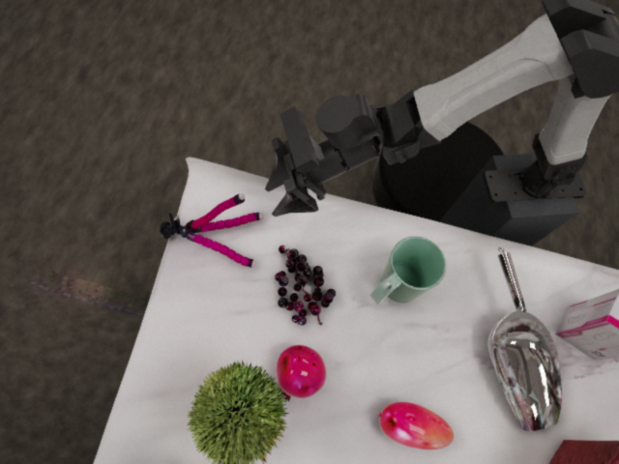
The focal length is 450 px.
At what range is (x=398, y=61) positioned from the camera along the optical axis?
6.412 ft

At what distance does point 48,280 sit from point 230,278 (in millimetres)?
999

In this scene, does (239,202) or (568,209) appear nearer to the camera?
(239,202)

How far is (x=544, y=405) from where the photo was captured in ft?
2.363

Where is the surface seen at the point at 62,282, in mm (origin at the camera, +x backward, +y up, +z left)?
(-1474, -166, 806)

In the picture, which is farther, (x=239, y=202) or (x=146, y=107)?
(x=146, y=107)

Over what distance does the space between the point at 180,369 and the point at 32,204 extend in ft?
3.898

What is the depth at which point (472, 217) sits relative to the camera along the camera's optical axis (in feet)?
3.377

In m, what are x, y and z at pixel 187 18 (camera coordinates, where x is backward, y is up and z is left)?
(-1.961, 0.925, 0.531)

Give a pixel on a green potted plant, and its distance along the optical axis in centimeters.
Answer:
(229,433), 48.0 centimeters

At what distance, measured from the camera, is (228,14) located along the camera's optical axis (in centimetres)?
198.7

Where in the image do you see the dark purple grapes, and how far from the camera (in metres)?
(317, 269), 0.756 metres

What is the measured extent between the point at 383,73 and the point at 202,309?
149.8cm

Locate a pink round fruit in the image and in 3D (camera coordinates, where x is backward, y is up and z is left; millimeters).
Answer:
(296, 370), at (-653, -201, 19)

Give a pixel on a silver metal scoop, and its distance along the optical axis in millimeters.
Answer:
(526, 353), 758 millimeters

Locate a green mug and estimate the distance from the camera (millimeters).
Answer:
[420,275], 792 millimeters

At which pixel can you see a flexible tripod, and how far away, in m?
(169, 229), 0.779 m

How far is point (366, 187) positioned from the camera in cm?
169.8

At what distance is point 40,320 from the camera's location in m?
1.423

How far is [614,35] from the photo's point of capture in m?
0.538

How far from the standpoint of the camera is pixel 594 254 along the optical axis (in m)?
1.657

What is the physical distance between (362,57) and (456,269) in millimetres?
1397

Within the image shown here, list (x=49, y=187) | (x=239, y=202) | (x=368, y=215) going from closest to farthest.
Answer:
1. (x=239, y=202)
2. (x=368, y=215)
3. (x=49, y=187)
